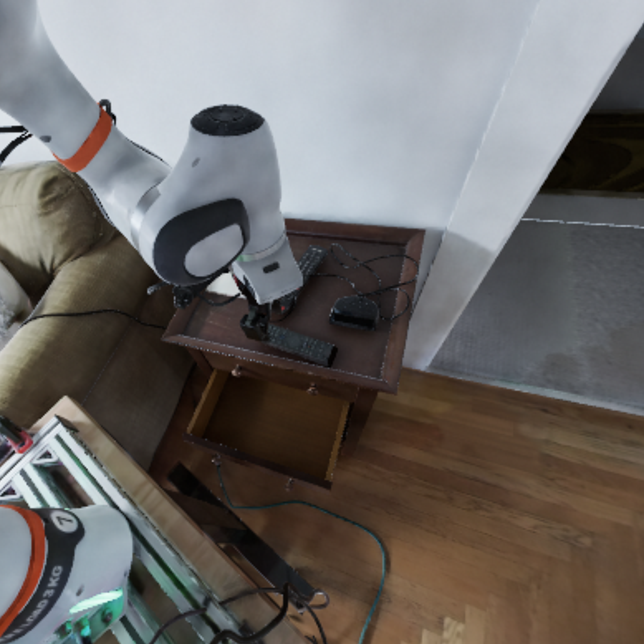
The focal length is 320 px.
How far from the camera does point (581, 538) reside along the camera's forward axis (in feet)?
3.51

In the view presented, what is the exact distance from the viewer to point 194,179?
11.59 inches

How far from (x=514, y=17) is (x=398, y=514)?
1.18m

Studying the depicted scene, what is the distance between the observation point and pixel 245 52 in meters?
0.66

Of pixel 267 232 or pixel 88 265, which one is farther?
pixel 88 265

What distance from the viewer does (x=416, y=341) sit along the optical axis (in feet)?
4.11

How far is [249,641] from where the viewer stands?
12.12 inches

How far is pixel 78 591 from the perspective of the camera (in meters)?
0.26

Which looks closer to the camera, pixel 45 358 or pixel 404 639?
pixel 45 358

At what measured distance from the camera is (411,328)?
47.13 inches

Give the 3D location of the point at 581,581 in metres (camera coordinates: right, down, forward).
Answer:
(0.703, 0.768, 1.003)

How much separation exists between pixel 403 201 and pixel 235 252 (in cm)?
58.9

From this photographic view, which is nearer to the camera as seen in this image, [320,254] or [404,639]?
[320,254]

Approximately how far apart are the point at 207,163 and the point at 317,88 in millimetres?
492

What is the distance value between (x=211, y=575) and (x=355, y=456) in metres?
0.85

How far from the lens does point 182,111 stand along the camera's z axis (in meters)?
0.75

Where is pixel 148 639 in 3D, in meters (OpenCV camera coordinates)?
(-0.224, 0.404, 0.304)

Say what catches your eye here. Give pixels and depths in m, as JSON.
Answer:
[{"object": "dark grey remote", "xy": [326, 358], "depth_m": 0.648}, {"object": "black electronic gadget", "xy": [366, 310], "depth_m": 0.688}]
